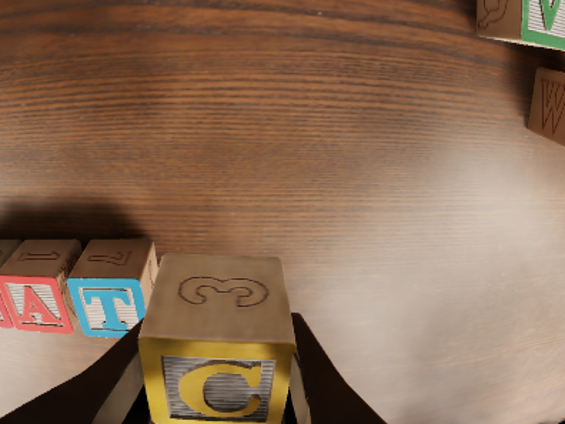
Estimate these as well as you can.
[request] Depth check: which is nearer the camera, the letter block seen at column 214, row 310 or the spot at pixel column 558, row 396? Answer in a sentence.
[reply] The nearer to the camera, of the letter block seen at column 214, row 310 and the spot at pixel column 558, row 396, is the letter block seen at column 214, row 310.
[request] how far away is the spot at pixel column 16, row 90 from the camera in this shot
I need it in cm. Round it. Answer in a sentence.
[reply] The spot at pixel column 16, row 90 sits 13 centimeters from the camera.
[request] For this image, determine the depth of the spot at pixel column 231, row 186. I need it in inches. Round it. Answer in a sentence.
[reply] In camera coordinates, the spot at pixel column 231, row 186 has a depth of 6 inches.
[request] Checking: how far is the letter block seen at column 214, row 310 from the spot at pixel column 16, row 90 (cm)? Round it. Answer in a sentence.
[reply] A straight line from the letter block seen at column 214, row 310 to the spot at pixel column 16, row 90 would be 12 centimeters long.
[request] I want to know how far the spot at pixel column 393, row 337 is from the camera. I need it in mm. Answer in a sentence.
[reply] The z-distance from the camera to the spot at pixel column 393, row 337 is 205 millimeters.
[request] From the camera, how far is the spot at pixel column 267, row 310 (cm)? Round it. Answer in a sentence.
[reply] The estimated depth of the spot at pixel column 267, row 310 from the camera is 8 centimeters.
